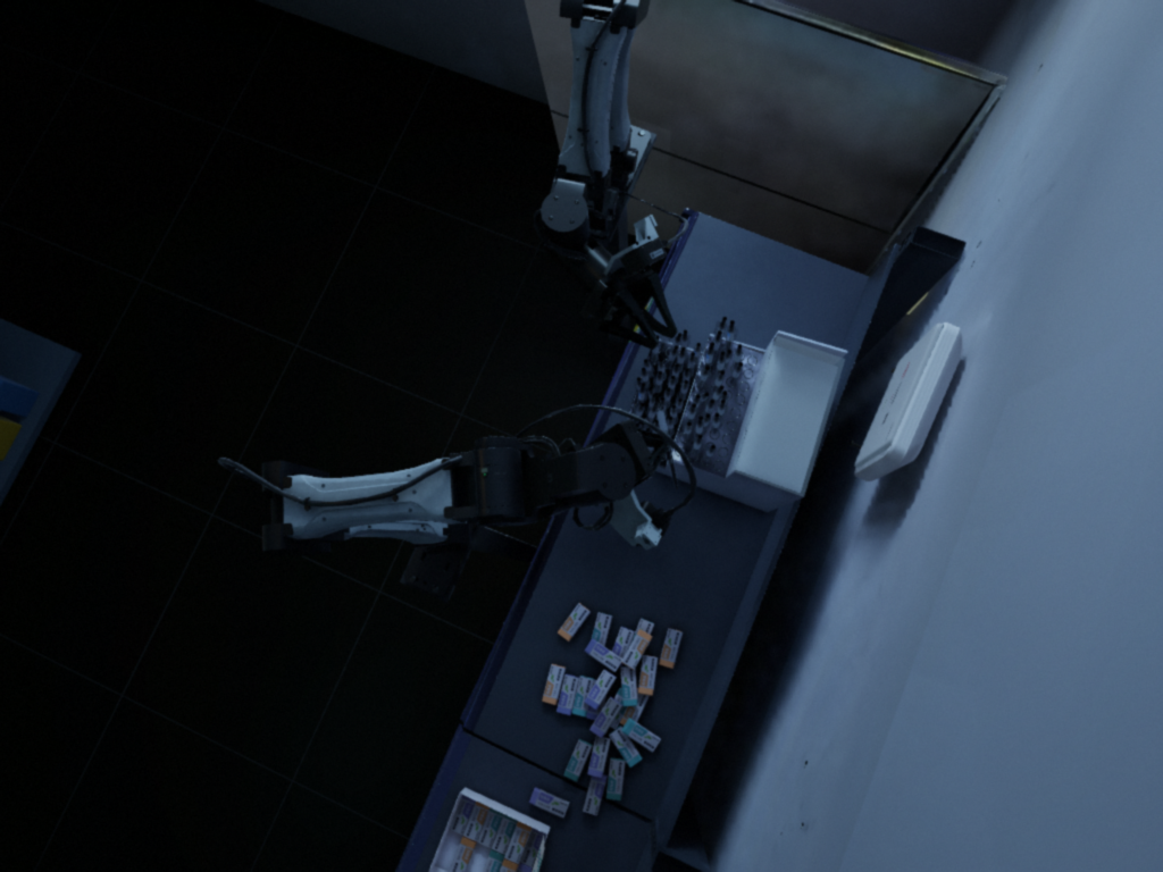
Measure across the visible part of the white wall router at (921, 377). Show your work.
Real size ~ 19.1 cm
Endpoints: (878, 477), (945, 322)
Size in the image = sqrt((945 - 878)**2 + (477 - 322)**2) = 169 px
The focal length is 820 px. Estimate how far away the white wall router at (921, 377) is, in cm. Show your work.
Distance from the camera = focal length * real size / size in the image = 820 * 19.1 / 169 = 92.7 cm
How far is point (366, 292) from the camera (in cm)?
268.2
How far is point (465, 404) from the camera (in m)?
2.590
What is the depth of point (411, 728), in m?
2.420
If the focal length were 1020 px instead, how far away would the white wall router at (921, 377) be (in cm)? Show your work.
Distance from the camera = focal length * real size / size in the image = 1020 * 19.1 / 169 = 115.3 cm
